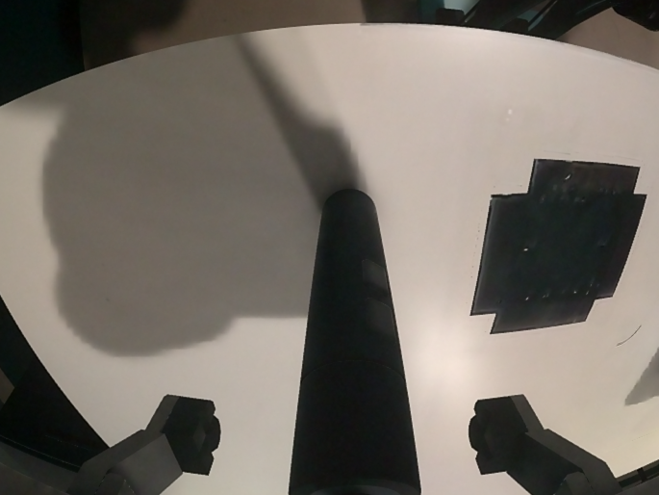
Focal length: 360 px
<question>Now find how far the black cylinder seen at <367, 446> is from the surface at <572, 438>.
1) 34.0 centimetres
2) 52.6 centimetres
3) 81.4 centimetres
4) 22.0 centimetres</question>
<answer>2)</answer>
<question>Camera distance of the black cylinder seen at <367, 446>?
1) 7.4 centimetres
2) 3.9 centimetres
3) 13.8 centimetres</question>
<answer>1)</answer>
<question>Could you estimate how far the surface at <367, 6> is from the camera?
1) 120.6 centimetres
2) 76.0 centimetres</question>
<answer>2)</answer>
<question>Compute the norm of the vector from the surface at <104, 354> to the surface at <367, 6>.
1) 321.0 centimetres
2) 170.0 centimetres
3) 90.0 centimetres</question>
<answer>3)</answer>
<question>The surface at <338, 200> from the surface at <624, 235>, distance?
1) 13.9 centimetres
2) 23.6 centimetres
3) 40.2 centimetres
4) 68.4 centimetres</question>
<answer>2)</answer>
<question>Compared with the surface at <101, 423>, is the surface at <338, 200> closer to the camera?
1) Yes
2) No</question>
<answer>1)</answer>
